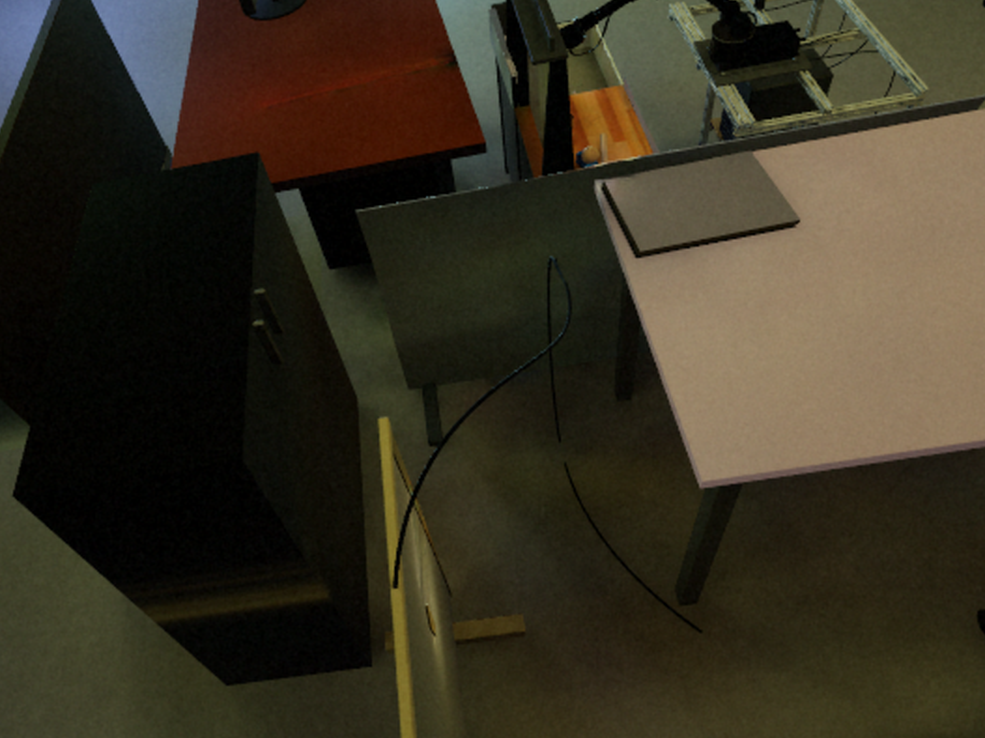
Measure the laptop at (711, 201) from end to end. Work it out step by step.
Real span ≈ 31.0 cm
Edges: (616, 220), (777, 188)
Span in the image = √((777 - 616)² + (220 - 188)²) = 164 px
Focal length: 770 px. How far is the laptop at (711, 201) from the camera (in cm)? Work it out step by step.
Distance = focal length × real span / span in the image = 770 × 31.0 / 164 = 145.5 cm
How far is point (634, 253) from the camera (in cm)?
147.8
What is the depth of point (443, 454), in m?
2.083
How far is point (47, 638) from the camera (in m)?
1.962
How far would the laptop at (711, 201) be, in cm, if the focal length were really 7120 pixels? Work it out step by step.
Distance = focal length × real span / span in the image = 7120 × 31.0 / 164 = 1345.9 cm
